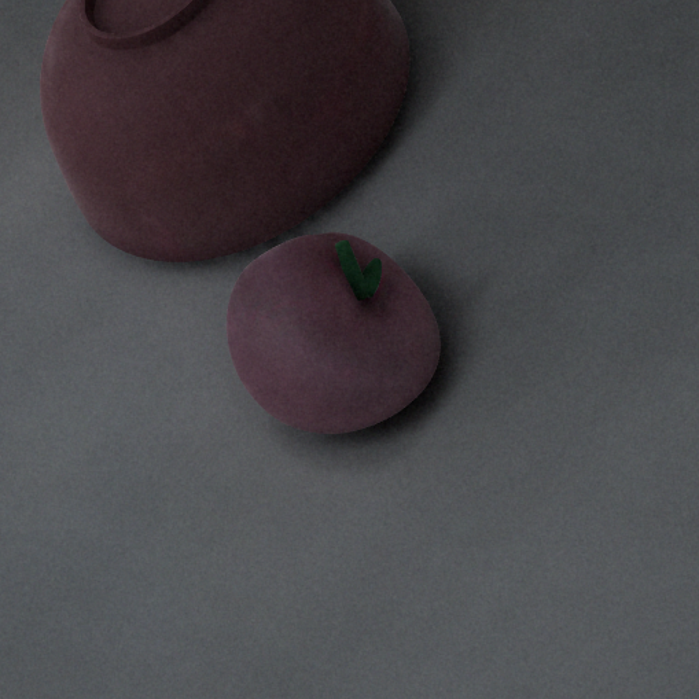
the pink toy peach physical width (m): 0.065
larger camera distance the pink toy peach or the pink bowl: pink bowl
